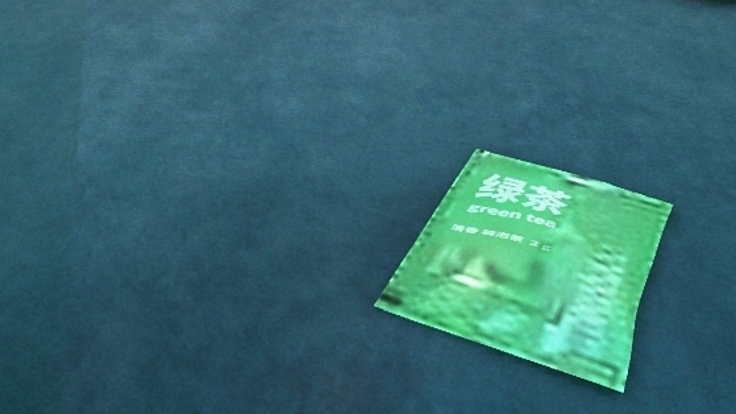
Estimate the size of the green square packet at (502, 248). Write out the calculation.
Actual size: about 8.4 cm
Opposite edges: (427, 222), (641, 296)
Apparent size = sqrt((641 - 427)^2 + (296 - 222)^2) = 226 px
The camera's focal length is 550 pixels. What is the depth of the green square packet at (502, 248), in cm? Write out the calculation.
Distance from the camera = focal length * actual size / apparent size = 550 * 8.4 / 226 = 20.4 cm
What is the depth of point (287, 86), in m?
0.309
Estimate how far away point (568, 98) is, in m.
0.287
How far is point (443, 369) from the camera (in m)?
0.180
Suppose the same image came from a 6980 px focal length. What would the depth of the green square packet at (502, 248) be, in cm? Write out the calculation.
Distance from the camera = focal length * actual size / apparent size = 6980 * 8.4 / 226 = 259.4 cm
